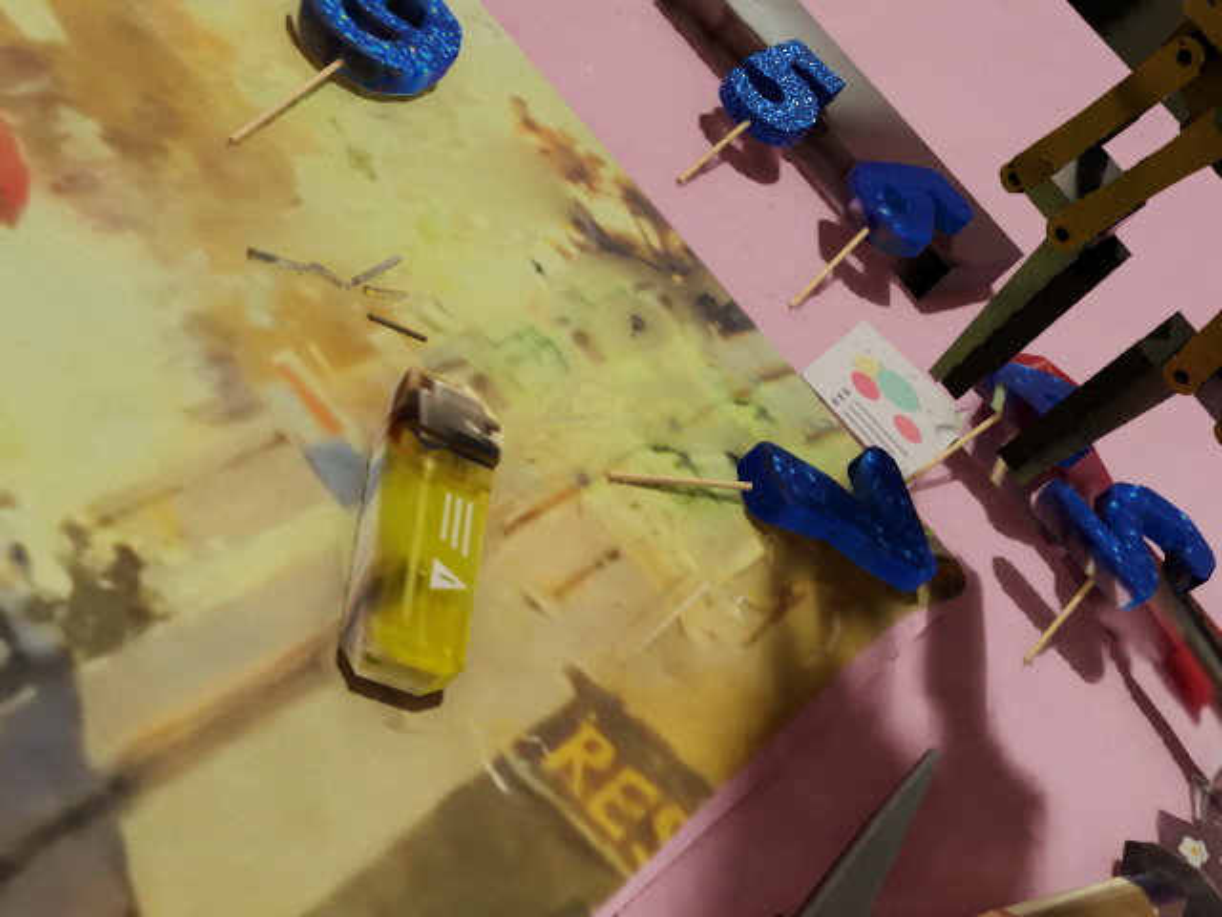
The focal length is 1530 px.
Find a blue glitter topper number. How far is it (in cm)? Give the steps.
Pixel: (1125, 549)
Edges: (1064, 481), (1119, 609)
Size in pixels = √((1119 − 1064)² + (609 − 481)²) = 139 px
True size ≈ 4.2 cm
Distance = focal length × true size / size in pixels = 1530 × 4.2 / 139 = 46.2 cm
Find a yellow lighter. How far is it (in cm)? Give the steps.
Pixel: (443, 484)
Edges: (361, 520), (482, 542)
Size in pixels = √((482 − 361)² + (542 − 520)²) = 123 px
True size ≈ 2.8 cm
Distance = focal length × true size / size in pixels = 1530 × 2.8 / 123 = 34.8 cm
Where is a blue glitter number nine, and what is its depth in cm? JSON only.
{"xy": [417, 35], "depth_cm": 44.0}
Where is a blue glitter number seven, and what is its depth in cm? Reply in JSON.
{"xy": [884, 505], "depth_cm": 44.3}
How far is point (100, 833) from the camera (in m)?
0.261
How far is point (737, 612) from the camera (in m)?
0.392
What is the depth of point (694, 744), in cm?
35.5
